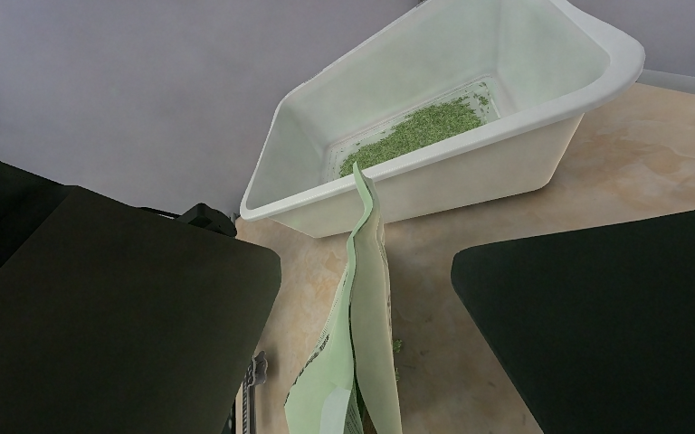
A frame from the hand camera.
1. Tell me the distance from the viewpoint to the white litter box at (442,56). Tell me briefly.
0.386 m from the camera.
2. Along the viewing direction, how far away is the point at (115,149)? Tell me briefly.
I'd estimate 0.485 m.
3. Give the depth of the point at (376,22) relative to the camera. Tell me briefly.
Around 0.499 m.
4. Okay, how far behind the point at (537,316) does the point at (537,183) sit? Tell me briefly.
0.205 m farther.
5. Of the two, the point at (363,244) and the point at (235,417), which is closest to the camera? Tell me briefly.
Should be the point at (363,244).
6. Range to the point at (519,14)? Tell me briefly.
0.265 m, roughly.
7. Please compute the straight-line distance between the white litter box at (442,56) and the point at (115,149). Tell me briefly.
Close to 0.697 m.
